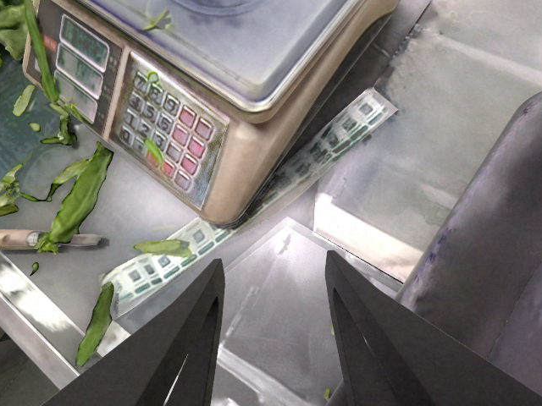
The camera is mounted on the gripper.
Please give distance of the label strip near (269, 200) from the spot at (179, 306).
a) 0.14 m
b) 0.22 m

b)

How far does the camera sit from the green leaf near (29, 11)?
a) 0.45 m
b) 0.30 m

b)

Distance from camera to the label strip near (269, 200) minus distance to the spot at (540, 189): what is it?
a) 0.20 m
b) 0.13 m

b)

